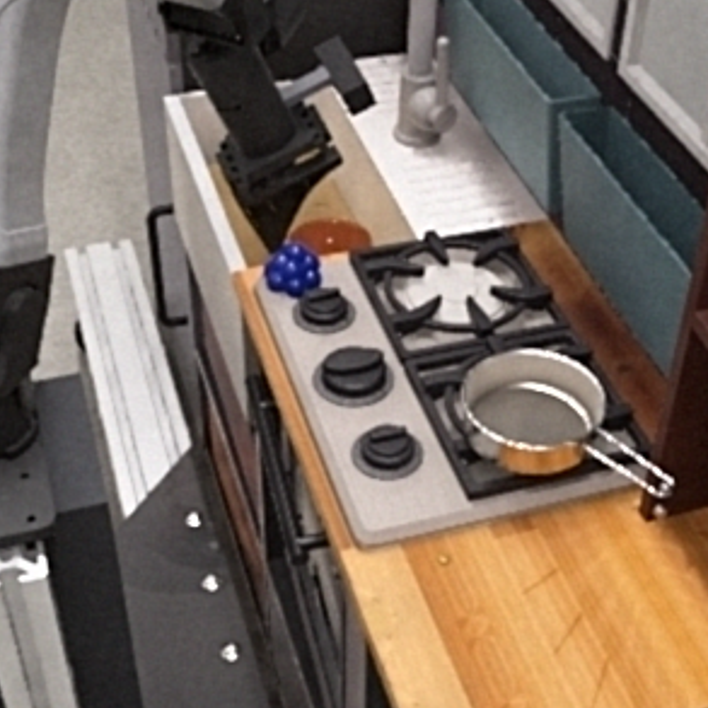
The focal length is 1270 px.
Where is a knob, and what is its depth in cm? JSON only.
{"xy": [385, 455], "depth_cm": 89.3}
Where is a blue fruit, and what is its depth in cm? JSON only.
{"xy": [300, 274], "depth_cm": 103.9}
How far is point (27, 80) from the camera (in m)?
0.782
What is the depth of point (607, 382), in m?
0.970
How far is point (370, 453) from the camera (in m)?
0.898
